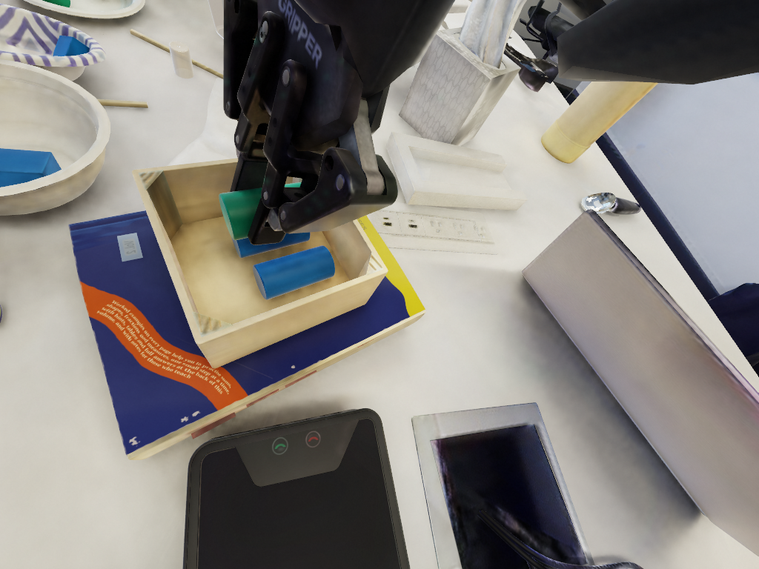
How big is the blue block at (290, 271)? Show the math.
True size ~ 6.3 cm
Edge pixels: (256, 283), (332, 258)
Size in pixels = sqrt((332 - 256)**2 + (283 - 258)**2) = 80 px
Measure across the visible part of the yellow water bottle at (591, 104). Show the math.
True size ~ 8.8 cm
Edge pixels: (580, 93), (611, 126)
Size in pixels = sqrt((611 - 580)**2 + (126 - 93)**2) = 45 px
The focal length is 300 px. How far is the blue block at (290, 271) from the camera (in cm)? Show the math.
Depth = focal length * true size / size in pixels = 300 * 6.3 / 80 = 23.6 cm
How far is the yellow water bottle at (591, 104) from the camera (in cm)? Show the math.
Depth = focal length * true size / size in pixels = 300 * 8.8 / 45 = 58.7 cm
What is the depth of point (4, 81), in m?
0.260
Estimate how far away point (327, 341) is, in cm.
24.8
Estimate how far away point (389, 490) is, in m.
0.190
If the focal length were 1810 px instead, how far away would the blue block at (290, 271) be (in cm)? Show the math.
Depth = focal length * true size / size in pixels = 1810 * 6.3 / 80 = 142.5 cm
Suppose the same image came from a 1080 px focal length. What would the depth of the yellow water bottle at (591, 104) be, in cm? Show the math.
Depth = focal length * true size / size in pixels = 1080 * 8.8 / 45 = 211.2 cm
